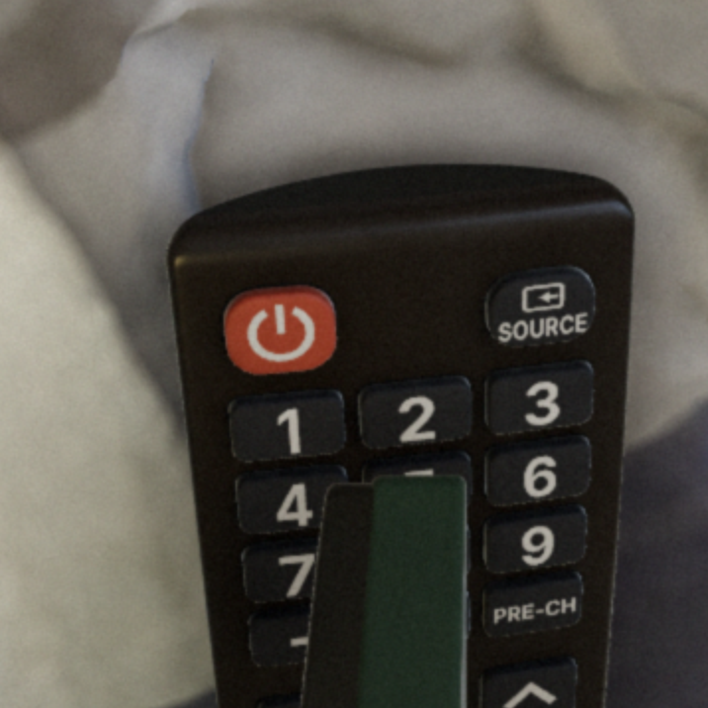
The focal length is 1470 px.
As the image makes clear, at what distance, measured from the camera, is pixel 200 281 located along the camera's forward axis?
129 millimetres

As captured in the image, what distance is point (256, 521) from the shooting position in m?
0.14

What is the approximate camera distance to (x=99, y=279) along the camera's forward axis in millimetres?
151

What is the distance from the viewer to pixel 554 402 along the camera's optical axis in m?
0.14

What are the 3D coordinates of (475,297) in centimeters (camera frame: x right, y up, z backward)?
(1.1, 0.5, -13.3)

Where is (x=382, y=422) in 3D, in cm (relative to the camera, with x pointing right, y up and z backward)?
(0.3, -0.6, -13.7)

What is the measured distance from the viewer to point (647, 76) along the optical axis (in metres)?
0.13

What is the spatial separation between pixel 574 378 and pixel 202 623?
0.212ft

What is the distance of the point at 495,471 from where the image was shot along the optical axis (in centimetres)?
14.2

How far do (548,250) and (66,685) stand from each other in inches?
3.78

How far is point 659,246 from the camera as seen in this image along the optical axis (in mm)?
143

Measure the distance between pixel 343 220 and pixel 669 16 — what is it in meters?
0.03

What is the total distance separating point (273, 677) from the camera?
0.15m

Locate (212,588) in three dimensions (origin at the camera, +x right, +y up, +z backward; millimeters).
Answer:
(-14, -23, -148)

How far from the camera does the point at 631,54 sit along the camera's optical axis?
12.9 cm
